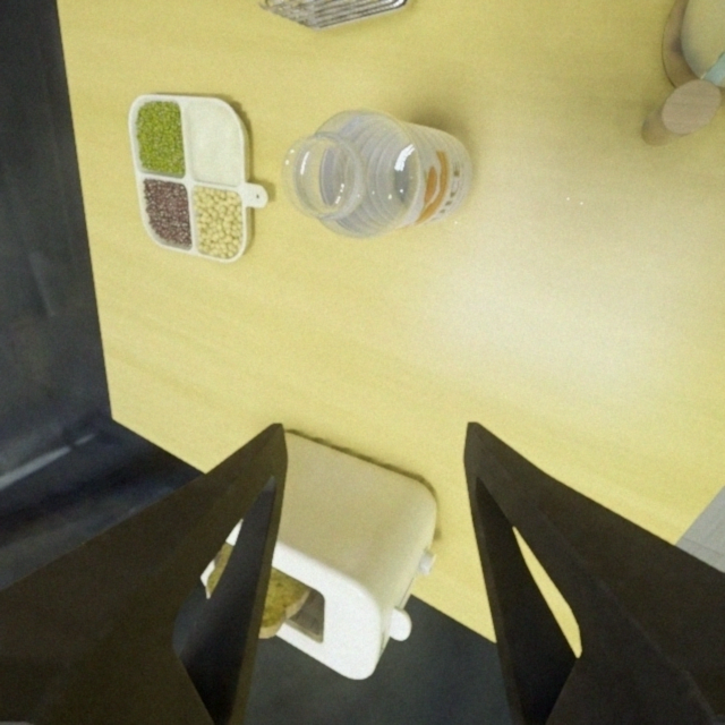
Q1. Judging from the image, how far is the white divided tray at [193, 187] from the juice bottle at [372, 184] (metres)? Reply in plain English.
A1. roughly 0.321 m

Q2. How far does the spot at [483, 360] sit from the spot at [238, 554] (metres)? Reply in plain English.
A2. I'd say 0.342 m.

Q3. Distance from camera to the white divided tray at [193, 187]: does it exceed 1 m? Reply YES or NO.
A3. NO

